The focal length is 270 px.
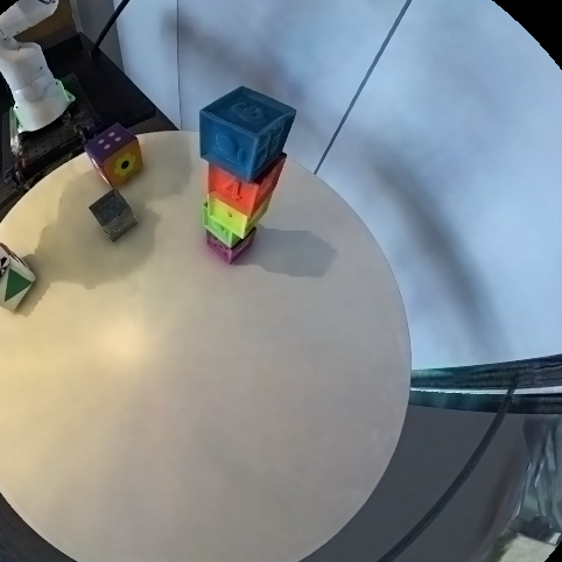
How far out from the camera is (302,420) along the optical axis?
14.42 inches

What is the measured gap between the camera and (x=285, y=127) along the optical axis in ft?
0.66

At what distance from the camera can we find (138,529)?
0.786 feet

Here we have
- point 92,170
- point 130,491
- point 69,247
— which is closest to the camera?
point 130,491

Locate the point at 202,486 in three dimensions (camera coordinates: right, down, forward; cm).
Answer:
(-11.0, 30.3, 29.7)

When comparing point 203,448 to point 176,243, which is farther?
point 176,243

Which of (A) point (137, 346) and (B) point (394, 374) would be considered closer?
(A) point (137, 346)

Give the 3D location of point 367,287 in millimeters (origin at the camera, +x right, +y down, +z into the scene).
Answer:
(158, 10, 466)

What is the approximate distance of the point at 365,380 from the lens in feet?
1.35

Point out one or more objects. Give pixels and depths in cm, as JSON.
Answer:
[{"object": "grey cube", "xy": [113, 203], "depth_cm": 34.9}, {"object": "red cube", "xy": [239, 201], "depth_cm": 25.4}, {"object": "multicoloured cube", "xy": [118, 157], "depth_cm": 36.2}]

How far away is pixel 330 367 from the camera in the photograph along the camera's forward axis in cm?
40.3

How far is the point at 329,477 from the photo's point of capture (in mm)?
345

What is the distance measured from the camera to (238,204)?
0.850ft

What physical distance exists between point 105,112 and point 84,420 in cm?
74.1

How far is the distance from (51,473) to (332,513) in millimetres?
483

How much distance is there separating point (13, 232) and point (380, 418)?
785 millimetres

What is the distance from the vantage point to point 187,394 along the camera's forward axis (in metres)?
0.34

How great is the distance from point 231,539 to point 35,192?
2.475 feet
